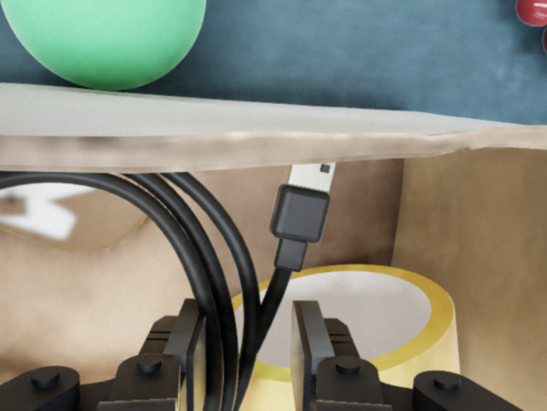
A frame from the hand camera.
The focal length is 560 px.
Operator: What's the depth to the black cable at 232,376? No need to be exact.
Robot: about 0.15 meters
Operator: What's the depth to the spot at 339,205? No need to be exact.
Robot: about 0.26 meters
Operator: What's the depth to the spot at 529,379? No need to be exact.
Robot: about 0.19 meters
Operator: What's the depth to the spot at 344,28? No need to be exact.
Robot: about 0.25 meters
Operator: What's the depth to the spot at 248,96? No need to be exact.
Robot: about 0.24 meters
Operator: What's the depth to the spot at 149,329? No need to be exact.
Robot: about 0.24 meters
